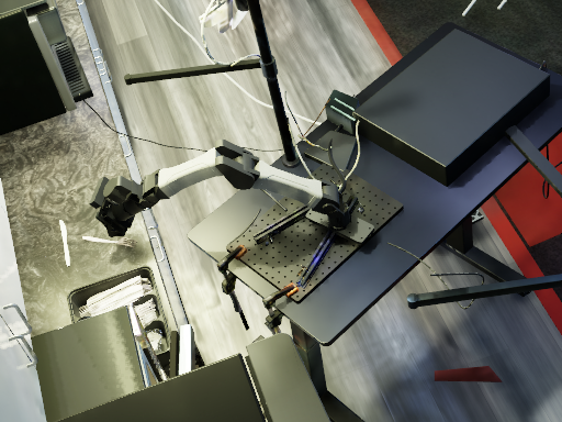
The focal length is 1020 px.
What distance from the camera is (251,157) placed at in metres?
2.73

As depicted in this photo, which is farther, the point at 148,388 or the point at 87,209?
the point at 87,209

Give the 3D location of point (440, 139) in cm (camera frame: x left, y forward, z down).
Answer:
(-46.7, 298.8, -21.0)

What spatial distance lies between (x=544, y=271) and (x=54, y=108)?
1.79m

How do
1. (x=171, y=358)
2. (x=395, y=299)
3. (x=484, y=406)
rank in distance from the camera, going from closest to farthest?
(x=171, y=358)
(x=484, y=406)
(x=395, y=299)

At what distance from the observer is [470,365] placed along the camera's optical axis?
11.230ft

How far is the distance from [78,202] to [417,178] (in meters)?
1.03

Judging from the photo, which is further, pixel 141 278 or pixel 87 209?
pixel 87 209

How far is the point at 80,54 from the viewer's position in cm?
358.1

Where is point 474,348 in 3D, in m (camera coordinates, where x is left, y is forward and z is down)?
(-0.657, 3.461, 0.467)

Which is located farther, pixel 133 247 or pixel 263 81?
pixel 263 81

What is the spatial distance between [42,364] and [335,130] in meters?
1.29

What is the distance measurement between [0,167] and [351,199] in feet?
3.77

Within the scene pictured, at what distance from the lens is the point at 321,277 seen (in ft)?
9.30

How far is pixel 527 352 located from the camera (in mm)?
3419

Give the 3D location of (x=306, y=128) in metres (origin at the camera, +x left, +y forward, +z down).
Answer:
(-0.108, 4.278, -0.347)

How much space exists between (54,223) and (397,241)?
3.385 feet

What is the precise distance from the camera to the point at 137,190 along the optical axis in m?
2.77

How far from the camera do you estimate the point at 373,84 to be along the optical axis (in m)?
3.32

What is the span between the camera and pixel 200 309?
3.76 m

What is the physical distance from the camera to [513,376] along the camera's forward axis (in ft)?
11.05

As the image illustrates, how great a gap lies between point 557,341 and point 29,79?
1.94 metres

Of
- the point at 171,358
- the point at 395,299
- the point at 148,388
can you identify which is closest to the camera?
the point at 148,388
